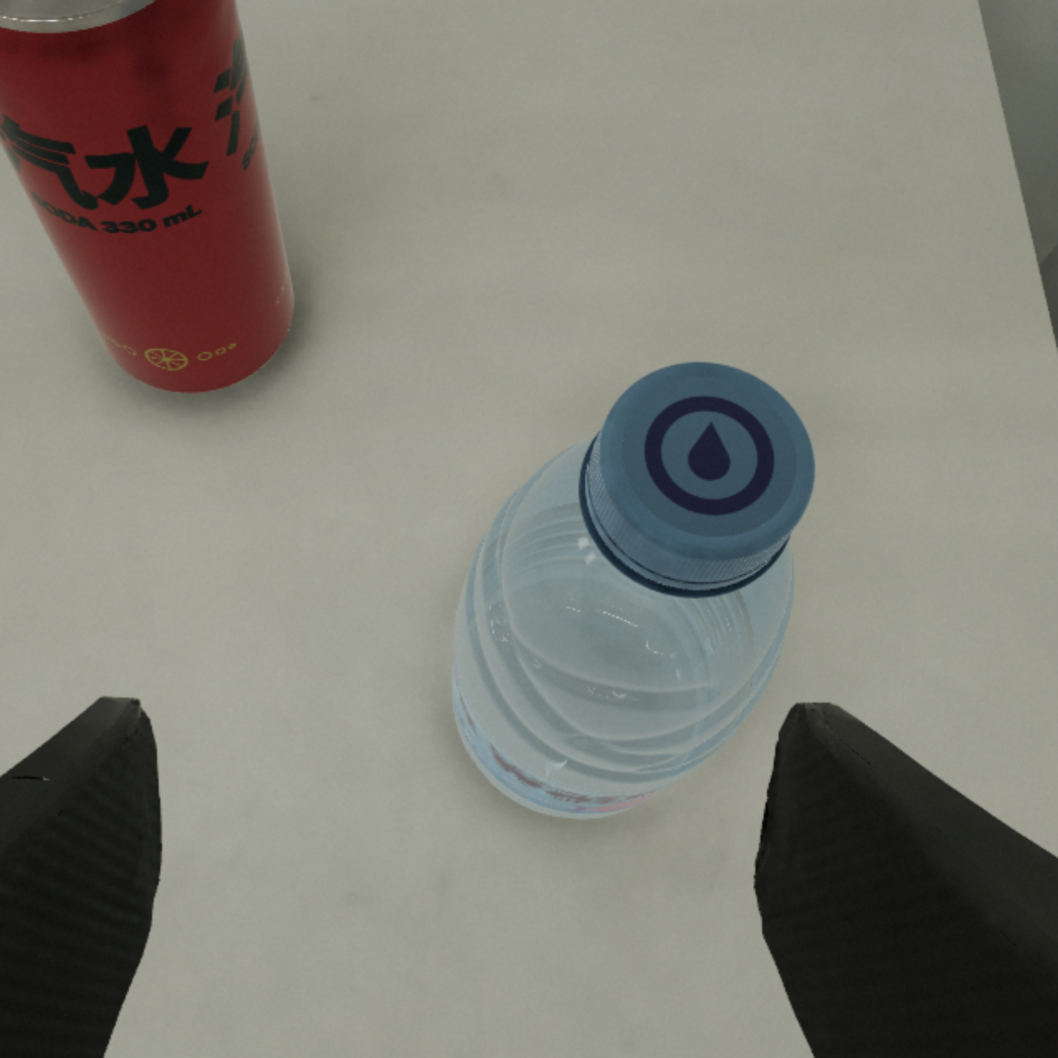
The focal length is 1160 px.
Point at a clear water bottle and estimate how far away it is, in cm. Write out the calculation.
Pixel: (561, 690)
Endpoints: (469, 568), (745, 719)
Apparent span = √((745 - 469)² + (719 - 568)²) = 315 px
Actual span ≈ 5.8 cm
Depth = focal length × actual span / apparent span = 1160 × 5.8 / 315 = 21.4 cm
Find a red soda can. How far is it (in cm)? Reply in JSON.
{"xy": [75, 98], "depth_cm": 21.9}
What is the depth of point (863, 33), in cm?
39.8
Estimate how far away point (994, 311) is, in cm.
36.1
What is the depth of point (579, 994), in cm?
28.9
